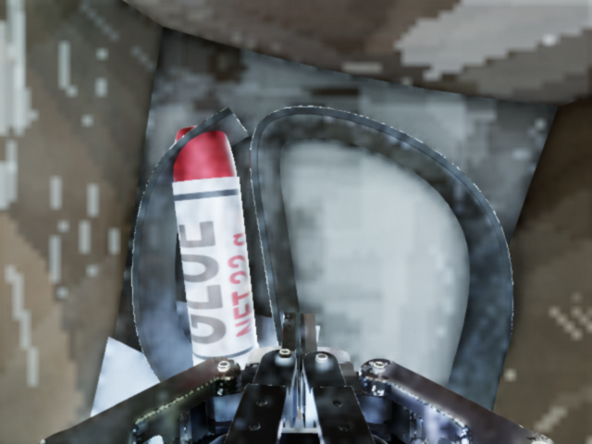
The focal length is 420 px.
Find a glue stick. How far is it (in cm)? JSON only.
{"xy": [197, 187], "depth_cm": 20.4}
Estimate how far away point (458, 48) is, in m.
0.151
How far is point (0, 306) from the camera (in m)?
0.137
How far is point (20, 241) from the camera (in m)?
0.142
